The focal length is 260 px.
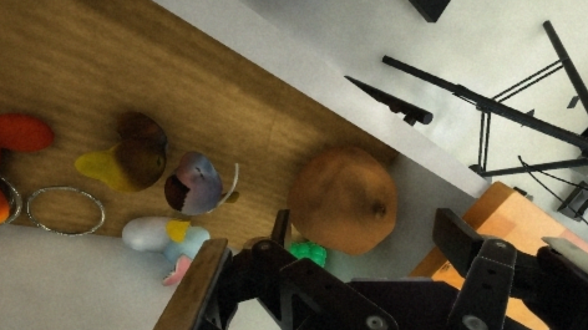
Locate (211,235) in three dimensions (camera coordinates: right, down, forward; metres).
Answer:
(-0.069, 0.062, 0.227)

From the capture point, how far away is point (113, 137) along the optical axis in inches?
6.28

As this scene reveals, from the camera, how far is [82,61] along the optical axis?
5.46 inches

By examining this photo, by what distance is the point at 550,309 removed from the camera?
9.2cm

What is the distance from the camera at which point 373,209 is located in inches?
6.66

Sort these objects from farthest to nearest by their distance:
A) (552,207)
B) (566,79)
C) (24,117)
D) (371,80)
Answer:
(552,207) > (566,79) > (371,80) > (24,117)

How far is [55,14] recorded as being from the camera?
128 millimetres

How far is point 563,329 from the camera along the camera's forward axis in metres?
0.084

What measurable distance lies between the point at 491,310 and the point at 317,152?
145mm

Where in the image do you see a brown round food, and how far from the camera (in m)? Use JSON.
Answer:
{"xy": [331, 189], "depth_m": 0.161}

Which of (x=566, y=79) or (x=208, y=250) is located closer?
(x=208, y=250)

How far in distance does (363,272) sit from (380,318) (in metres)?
0.156

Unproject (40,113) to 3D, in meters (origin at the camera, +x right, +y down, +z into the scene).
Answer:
(-0.125, -0.024, 0.145)

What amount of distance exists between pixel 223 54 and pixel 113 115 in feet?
0.223

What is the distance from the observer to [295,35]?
61.6cm

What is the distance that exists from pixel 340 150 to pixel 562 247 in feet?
0.375

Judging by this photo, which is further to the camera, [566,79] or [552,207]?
[552,207]

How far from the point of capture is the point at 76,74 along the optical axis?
0.141 m
